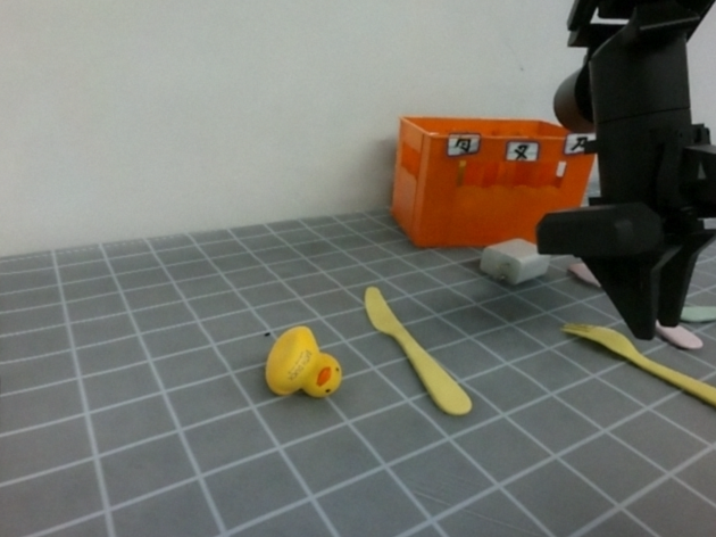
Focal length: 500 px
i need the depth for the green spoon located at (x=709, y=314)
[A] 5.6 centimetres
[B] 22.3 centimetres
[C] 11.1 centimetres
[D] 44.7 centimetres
D
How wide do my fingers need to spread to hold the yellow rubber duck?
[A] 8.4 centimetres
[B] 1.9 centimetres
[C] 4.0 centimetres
C
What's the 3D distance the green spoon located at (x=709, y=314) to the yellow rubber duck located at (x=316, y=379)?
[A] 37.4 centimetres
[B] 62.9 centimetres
A
